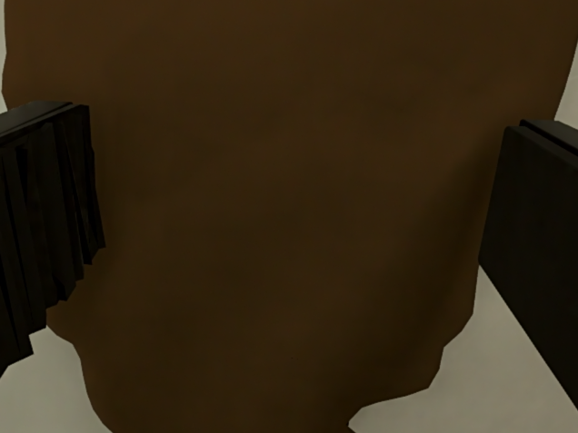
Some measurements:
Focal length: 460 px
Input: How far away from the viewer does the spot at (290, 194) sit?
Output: 0.095 meters
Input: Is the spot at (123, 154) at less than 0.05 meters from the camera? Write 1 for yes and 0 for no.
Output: 0
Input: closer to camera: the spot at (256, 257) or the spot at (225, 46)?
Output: the spot at (225, 46)
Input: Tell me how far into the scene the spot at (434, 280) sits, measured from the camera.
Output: 0.109 meters
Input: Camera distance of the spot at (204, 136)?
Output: 0.092 meters
